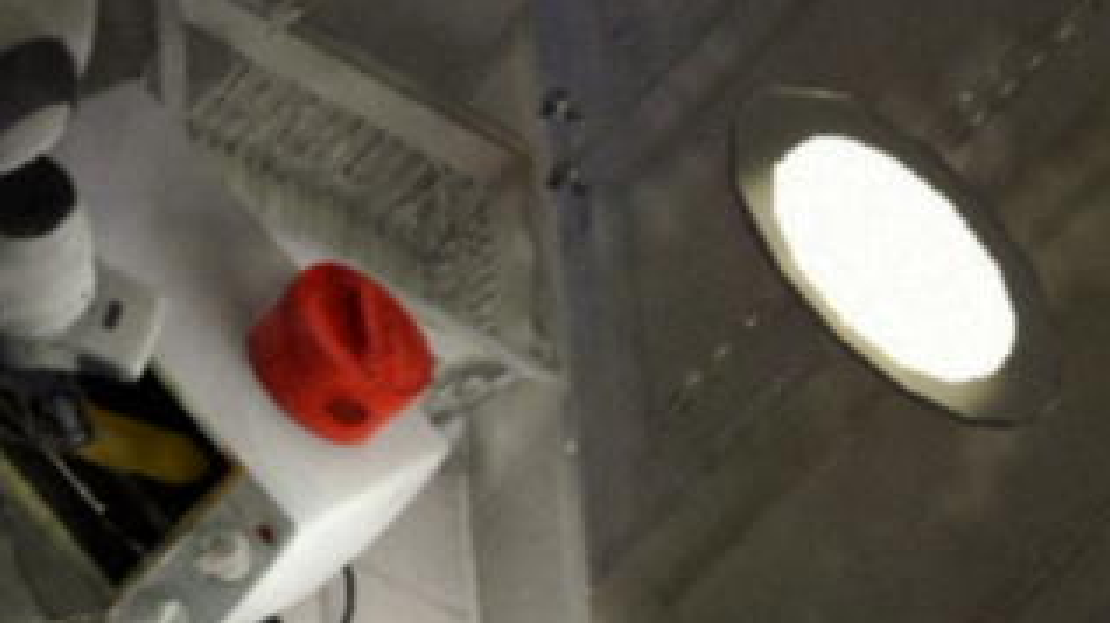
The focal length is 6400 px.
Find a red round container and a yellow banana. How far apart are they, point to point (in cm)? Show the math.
Red round container: pixel (390, 369), depth ~ 447.8 cm
Yellow banana: pixel (176, 453), depth ~ 452.1 cm
Gap across the image ~ 16.4 cm
Depth gap = 452.1 - 447.8 = 4.3 cm
Total distance = sqrt(gap across the image**2 + depth gap**2) = sqrt(16.4**2 + 4.3**2) = 17.0 cm
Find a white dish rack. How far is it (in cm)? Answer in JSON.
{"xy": [386, 92], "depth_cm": 496.6}
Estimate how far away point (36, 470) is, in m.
4.52
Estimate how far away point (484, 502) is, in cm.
488.7
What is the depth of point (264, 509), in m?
4.40
